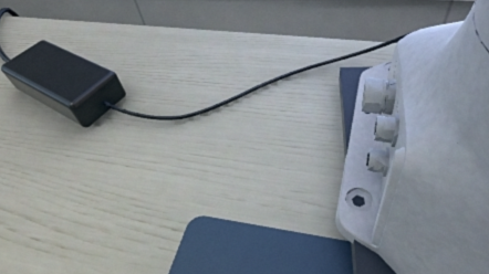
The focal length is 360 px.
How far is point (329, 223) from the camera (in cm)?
24.5
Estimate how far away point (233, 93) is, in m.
0.334
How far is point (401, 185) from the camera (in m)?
0.168
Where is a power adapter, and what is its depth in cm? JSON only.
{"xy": [76, 91], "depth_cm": 30.5}
